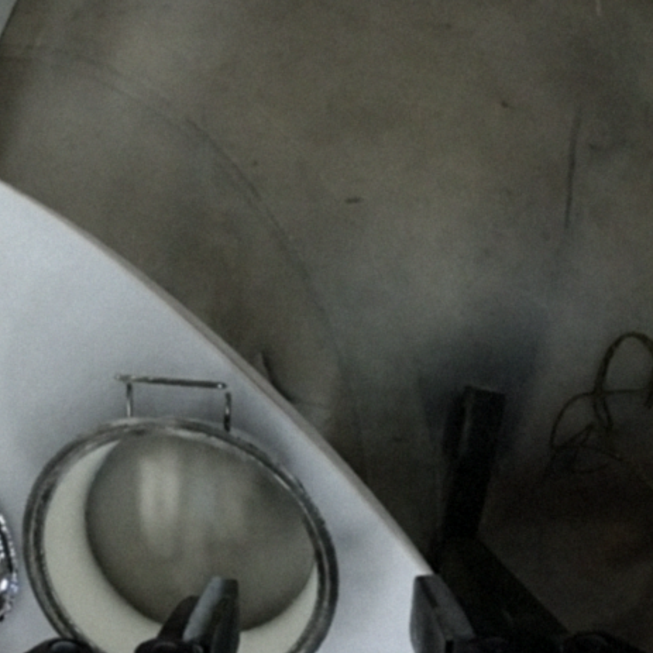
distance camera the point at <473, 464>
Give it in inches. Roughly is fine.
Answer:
33 inches
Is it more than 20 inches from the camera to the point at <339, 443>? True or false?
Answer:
true
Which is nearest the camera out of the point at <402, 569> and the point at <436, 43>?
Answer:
the point at <402, 569>
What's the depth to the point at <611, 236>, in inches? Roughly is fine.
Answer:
36 inches
